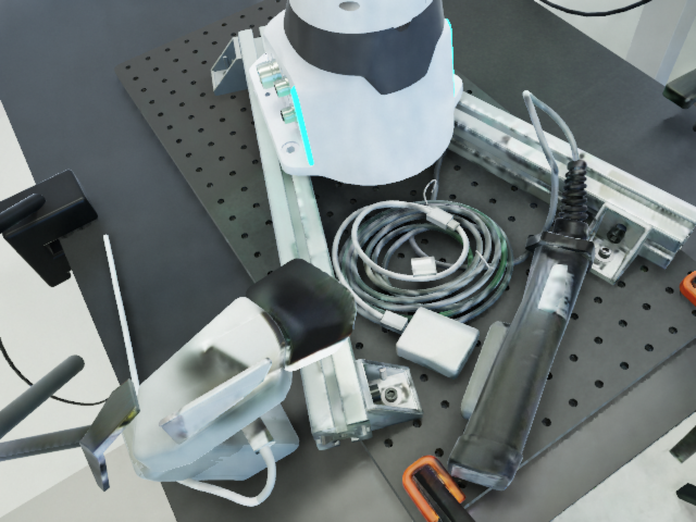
I need to know: is the electronic equipment near (255,343) nearer the camera than the white charger near (454,343) is? Answer: Yes
I need to know: is the spot at (632,486) nearer the camera than the spot at (9,34) is? Answer: No
I need to know: is the spot at (476,261) nearer the camera than the spot at (333,442) is? Answer: No
